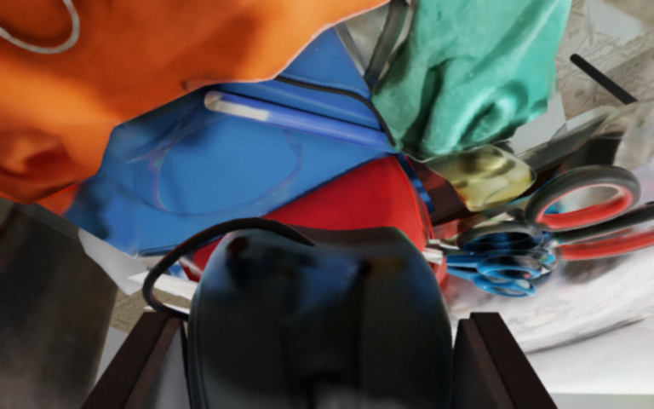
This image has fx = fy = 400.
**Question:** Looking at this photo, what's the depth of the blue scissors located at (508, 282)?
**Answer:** 0.236 meters from the camera.

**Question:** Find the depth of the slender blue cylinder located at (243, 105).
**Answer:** The depth is 0.234 meters.

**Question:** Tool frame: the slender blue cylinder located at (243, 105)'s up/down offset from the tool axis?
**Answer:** I'd say 0.028 meters up.

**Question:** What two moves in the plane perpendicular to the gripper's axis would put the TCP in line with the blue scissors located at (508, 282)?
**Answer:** It's 0.110 meters right and 0.067 meters down in the gripper's frame.

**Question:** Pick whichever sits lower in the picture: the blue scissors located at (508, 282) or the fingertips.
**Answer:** The fingertips are lower in the picture.

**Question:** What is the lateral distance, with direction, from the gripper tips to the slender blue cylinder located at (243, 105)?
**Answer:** Around 0.048 meters left.

